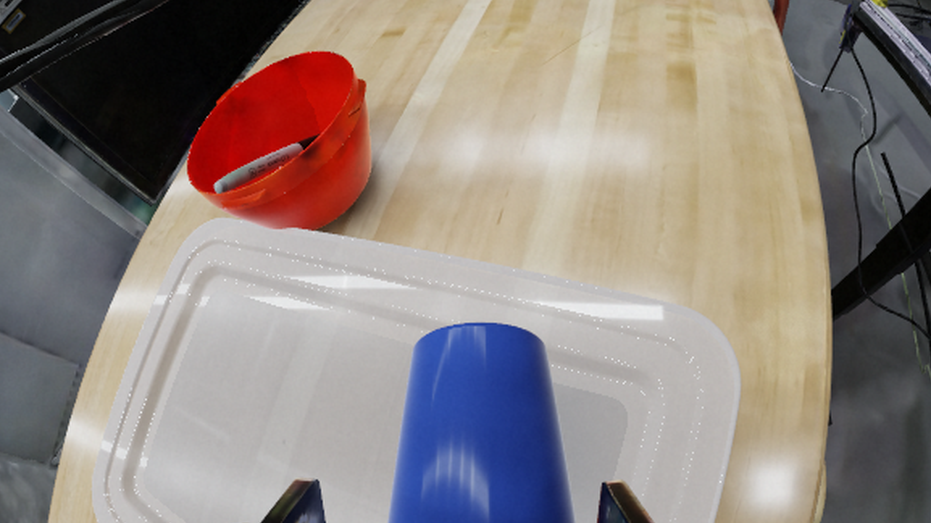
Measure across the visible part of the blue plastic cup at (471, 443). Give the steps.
Real size: about 6.5 cm
Opposite edges: (398, 443), (562, 443)
Size in the image = 562 - 398 = 164 px
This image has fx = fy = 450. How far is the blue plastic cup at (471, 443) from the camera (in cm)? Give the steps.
Depth = focal length * real size / size in the image = 450 * 6.5 / 164 = 17.8 cm
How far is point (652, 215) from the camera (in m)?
0.262
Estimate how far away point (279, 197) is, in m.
0.246
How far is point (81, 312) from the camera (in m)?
1.013
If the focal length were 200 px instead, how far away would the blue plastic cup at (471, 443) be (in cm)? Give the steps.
Depth = focal length * real size / size in the image = 200 * 6.5 / 164 = 7.9 cm
